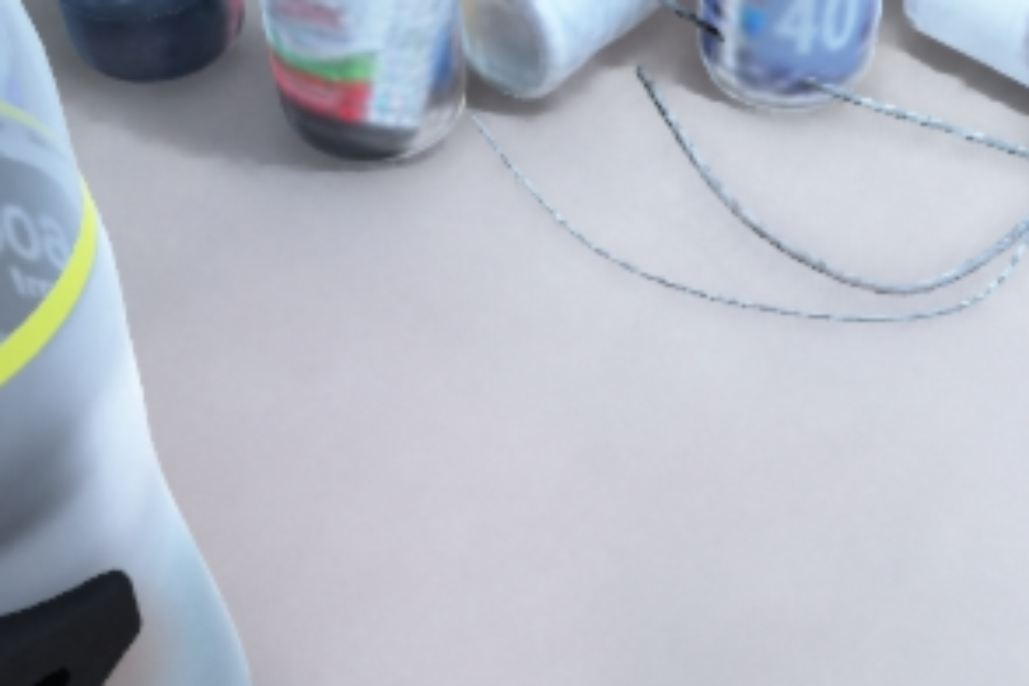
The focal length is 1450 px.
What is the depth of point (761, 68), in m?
0.474
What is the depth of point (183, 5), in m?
0.478
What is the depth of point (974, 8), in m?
0.478
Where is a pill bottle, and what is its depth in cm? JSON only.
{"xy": [334, 26], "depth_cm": 42.5}
